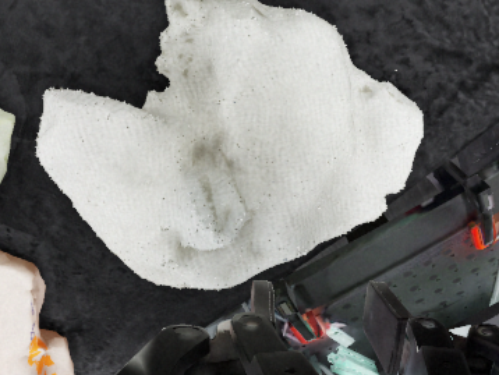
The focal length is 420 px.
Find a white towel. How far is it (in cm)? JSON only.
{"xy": [289, 89], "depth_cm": 23.8}
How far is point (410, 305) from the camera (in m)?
0.471
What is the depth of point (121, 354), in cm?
42.4
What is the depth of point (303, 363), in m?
0.093
